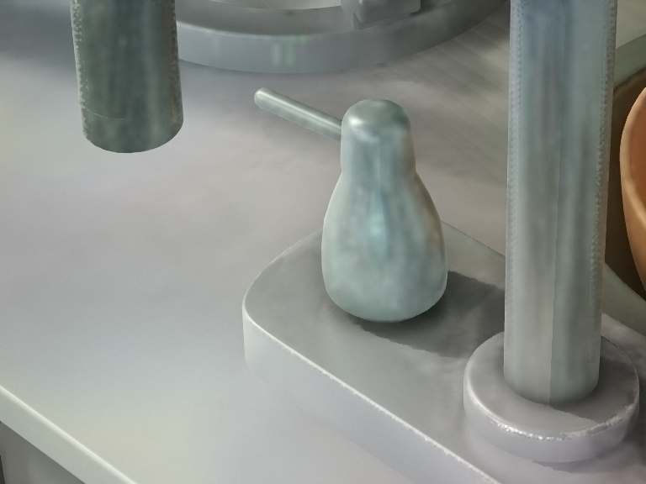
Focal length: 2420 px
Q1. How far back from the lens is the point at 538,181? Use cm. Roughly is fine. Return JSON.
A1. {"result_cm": 46}

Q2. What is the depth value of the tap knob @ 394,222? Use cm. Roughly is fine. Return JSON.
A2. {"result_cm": 51}

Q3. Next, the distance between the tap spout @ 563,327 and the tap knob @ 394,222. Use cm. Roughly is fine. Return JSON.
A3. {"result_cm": 5}

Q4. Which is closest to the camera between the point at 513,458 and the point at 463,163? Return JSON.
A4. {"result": "point at 513,458"}

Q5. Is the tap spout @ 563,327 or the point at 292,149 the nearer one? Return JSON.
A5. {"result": "tap spout @ 563,327"}

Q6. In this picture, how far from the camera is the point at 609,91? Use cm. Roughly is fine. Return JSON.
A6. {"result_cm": 45}

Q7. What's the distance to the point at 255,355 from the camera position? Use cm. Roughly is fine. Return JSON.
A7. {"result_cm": 54}

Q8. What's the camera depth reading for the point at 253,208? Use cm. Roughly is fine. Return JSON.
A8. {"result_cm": 59}

